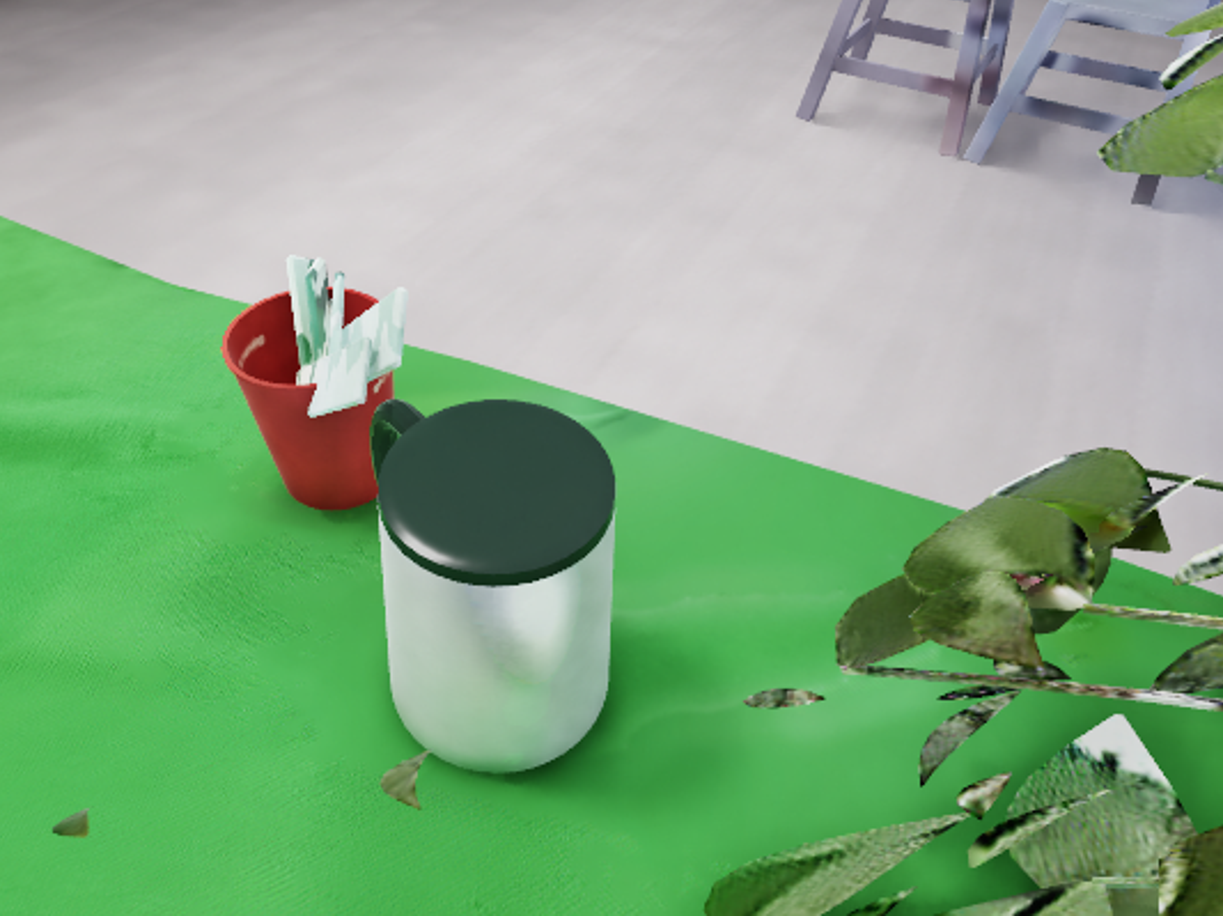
Question: Test: the white lidded mug width greater than 0.042 m? Yes or no?
Answer: Yes

Question: What would the white lidded mug measure tip to tip (m)?
Answer: I make the white lidded mug about 0.128 m.

Question: distance camera the green potted plant @ (x=1042, y=565)
Use m.
Answer: About 0.224 m.

